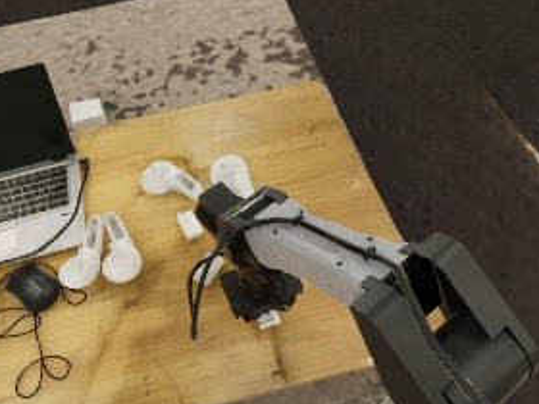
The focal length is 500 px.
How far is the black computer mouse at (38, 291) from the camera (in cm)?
90.6
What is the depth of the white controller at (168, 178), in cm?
99.1
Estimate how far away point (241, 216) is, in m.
0.533
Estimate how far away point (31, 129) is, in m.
0.974
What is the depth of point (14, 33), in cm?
165.2
